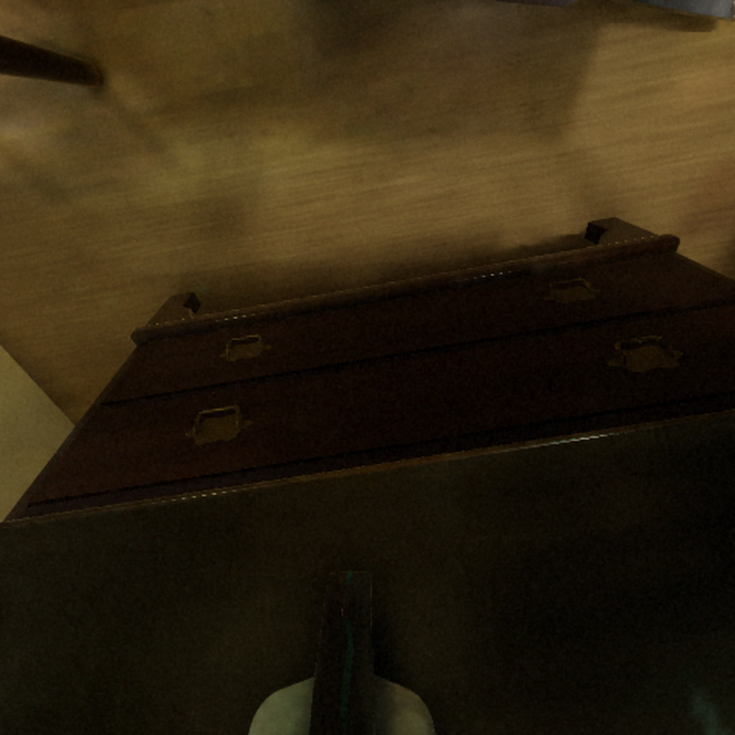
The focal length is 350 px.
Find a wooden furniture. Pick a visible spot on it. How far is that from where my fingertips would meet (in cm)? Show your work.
Where the fingertips would meet: at (350, 596), depth ≈ 10.1 cm
Wooden furniture: at (210, 360), depth ≈ 57.9 cm
Ahead = object depth - fingertip depth = 57.9 - 10.1 = 47.8 cm
Right of the fingertips ≈ -25.5 cm
Down from the fingertips ≈ -7.8 cm
Total distance = sqrt(ahead^2 + right^2 + down^2) = sqrt(47.8^2 + (-25.5)^2 + (-7.8)^2) = 54.7 cm
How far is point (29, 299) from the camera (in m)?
0.783
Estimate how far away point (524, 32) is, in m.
0.563
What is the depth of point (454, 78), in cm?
59.3
